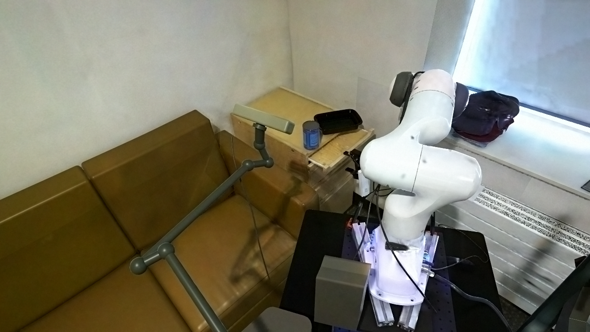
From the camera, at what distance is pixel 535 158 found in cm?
126.4

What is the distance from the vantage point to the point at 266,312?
80.8cm

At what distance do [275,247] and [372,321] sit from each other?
63.6 centimetres

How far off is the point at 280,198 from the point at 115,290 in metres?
0.76

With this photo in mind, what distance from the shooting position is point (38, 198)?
1149 millimetres

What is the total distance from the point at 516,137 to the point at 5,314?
2.12 meters

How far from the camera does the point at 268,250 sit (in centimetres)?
139.5

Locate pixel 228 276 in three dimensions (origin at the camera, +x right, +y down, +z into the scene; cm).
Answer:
(-27.2, 45.1, 130.7)

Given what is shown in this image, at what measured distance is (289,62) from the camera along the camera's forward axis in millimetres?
1928

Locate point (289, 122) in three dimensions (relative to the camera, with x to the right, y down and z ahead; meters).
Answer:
(-0.013, -0.096, 0.712)

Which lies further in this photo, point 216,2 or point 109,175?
point 216,2

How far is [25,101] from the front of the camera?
112.7cm

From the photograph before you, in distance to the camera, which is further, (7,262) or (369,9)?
(369,9)

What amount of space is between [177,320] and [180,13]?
1.24 metres

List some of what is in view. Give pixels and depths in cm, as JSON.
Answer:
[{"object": "blue canister", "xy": [308, 141], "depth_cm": 143.1}, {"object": "black tray", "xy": [341, 121], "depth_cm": 161.2}]

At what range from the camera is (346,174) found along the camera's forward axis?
179.2 cm

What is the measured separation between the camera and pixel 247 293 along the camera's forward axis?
128.0 centimetres

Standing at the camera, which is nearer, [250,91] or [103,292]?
[103,292]
